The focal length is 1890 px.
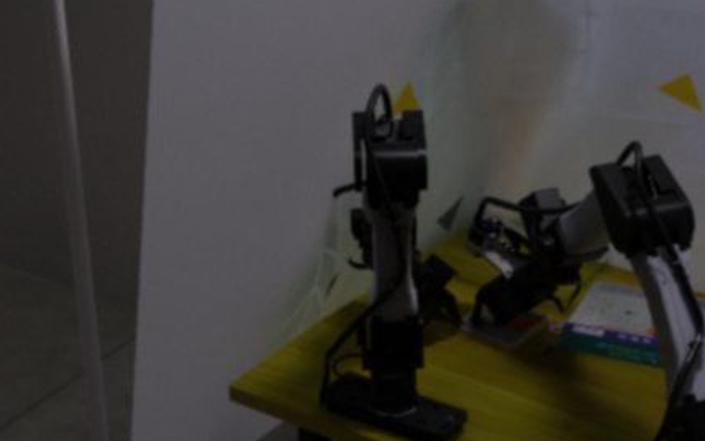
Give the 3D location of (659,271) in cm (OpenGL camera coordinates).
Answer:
(37.5, -6.2, -229.4)

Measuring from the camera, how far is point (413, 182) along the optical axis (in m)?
2.341

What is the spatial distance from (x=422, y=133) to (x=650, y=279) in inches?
13.26

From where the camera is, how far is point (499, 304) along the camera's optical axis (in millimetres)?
2684

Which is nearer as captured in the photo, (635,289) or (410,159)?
(410,159)

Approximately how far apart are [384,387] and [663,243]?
433 millimetres

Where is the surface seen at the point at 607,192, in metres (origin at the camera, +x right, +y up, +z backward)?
(0.316, 0.035, -2.335)

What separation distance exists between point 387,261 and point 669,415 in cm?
42.3

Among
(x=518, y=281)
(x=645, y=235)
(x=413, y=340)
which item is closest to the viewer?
(x=645, y=235)

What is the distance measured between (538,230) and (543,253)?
0.262 feet

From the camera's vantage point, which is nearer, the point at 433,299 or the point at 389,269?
the point at 389,269

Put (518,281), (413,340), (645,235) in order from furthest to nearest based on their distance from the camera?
(518,281) > (413,340) > (645,235)

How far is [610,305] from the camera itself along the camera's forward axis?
276.2 centimetres

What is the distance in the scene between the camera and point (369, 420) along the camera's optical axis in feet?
8.352

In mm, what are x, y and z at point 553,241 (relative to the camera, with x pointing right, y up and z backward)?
(272, -29, -2551)

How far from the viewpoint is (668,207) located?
231.4cm

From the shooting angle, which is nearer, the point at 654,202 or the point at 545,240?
the point at 654,202

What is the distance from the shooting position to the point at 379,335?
2.487 m

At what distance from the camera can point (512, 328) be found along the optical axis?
275.4cm

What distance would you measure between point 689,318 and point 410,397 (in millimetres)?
423

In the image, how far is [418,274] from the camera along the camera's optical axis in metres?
2.663

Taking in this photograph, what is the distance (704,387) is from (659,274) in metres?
0.147

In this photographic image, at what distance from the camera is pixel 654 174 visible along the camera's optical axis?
2.353 meters
